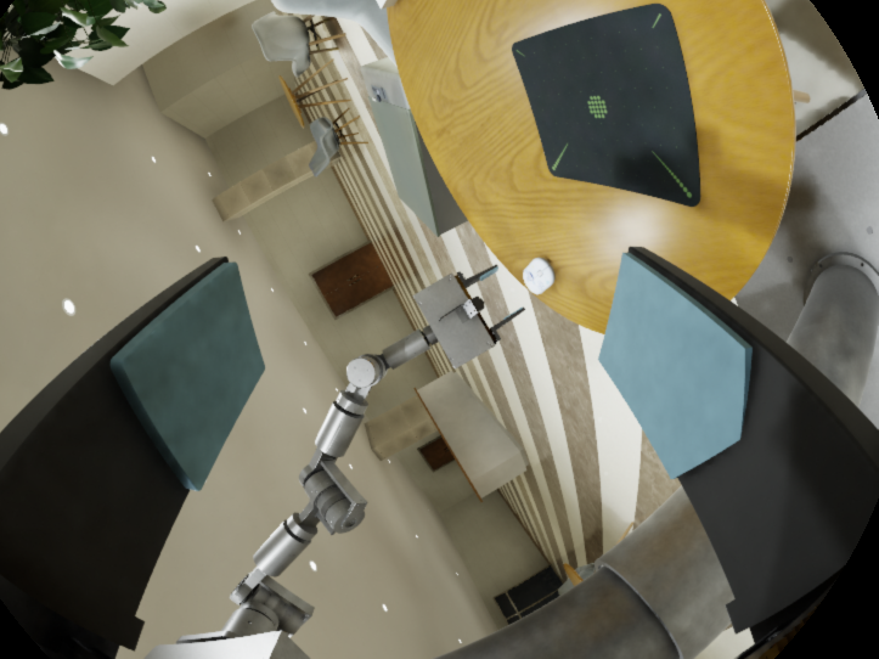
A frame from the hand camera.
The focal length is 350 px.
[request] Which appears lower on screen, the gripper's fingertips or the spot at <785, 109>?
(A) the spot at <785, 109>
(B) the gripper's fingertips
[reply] (B) the gripper's fingertips
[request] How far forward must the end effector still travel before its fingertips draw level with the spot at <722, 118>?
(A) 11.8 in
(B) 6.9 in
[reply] (B) 6.9 in
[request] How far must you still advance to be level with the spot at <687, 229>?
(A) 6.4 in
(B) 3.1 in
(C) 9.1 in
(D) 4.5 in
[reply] (C) 9.1 in
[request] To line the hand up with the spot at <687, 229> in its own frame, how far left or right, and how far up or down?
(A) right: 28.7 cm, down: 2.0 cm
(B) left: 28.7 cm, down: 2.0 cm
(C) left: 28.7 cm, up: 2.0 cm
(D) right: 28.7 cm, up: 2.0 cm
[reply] (A) right: 28.7 cm, down: 2.0 cm
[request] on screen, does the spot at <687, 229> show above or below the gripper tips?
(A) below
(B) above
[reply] (B) above
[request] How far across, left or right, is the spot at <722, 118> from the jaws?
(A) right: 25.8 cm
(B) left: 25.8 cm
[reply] (A) right: 25.8 cm
